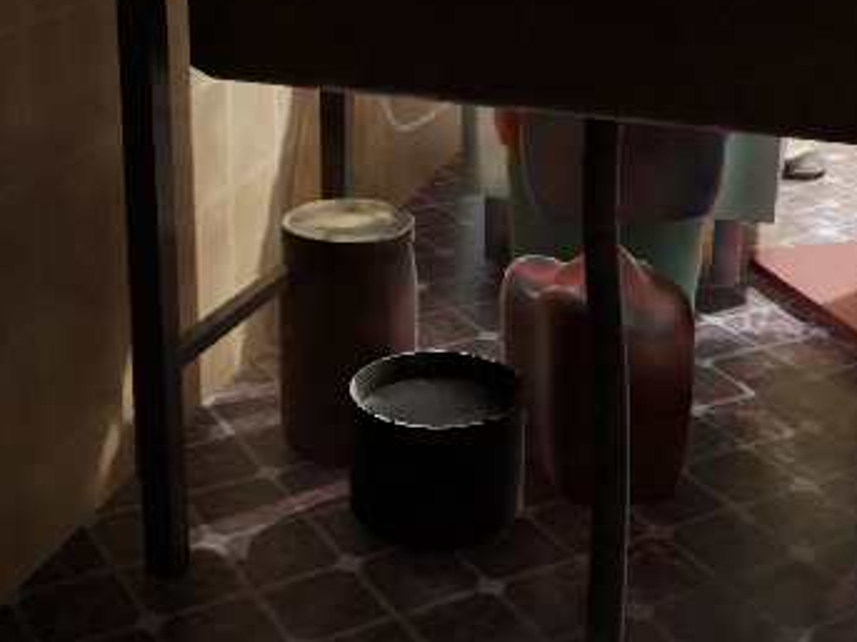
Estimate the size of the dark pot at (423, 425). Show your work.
Actual size ~ 18.4 cm
Edge pixels: (349, 452), (524, 452)
Size in pixels = 524 - 349 = 175 px
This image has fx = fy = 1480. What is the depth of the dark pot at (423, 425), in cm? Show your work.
Distance from the camera = focal length * actual size / size in pixels = 1480 * 18.4 / 175 = 155.6 cm
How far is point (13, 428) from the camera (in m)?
1.434
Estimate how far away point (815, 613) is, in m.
1.458
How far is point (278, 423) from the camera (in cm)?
181.9
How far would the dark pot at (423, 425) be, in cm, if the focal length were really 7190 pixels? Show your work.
Distance from the camera = focal length * actual size / size in pixels = 7190 * 18.4 / 175 = 756.0 cm
